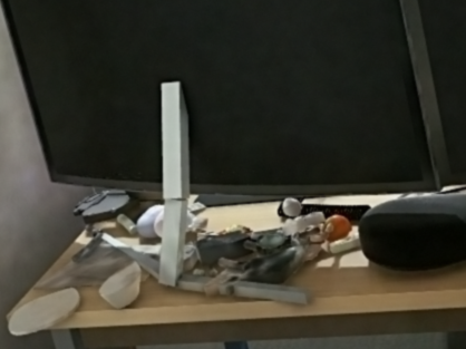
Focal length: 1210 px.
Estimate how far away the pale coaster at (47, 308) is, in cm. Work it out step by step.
True size ≈ 10.8 cm
Edge pixels: (9, 325), (80, 298)
Size in pixels = sqrt((80 - 9)^2 + (325 - 298)^2) = 76 px
Distance = focal length * true size / size in pixels = 1210 * 10.8 / 76 = 171.9 cm
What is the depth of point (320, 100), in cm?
164.3
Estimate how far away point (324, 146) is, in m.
1.662
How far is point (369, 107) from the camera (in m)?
1.627
